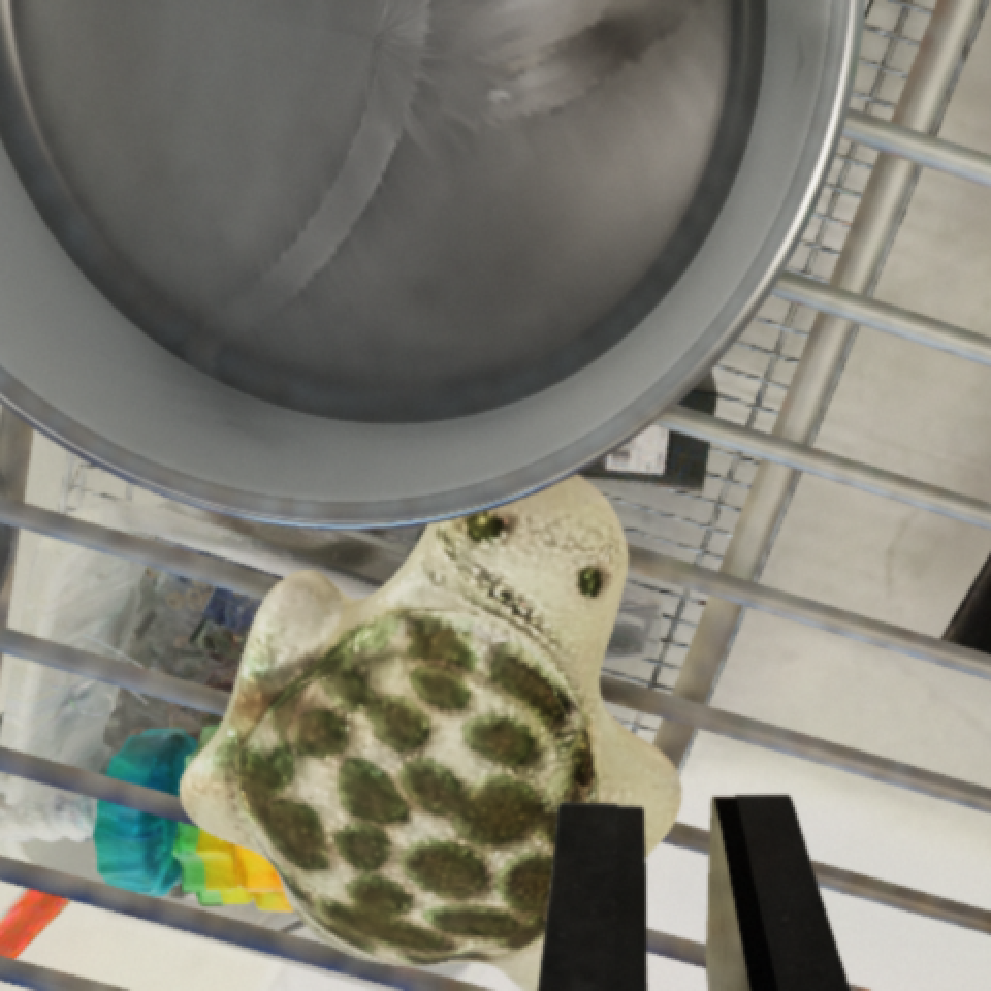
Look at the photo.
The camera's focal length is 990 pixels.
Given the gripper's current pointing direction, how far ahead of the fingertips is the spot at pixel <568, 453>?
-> 0.016 m
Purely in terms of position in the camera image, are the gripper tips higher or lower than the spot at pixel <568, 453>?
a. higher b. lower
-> b
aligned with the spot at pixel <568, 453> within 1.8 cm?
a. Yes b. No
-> b
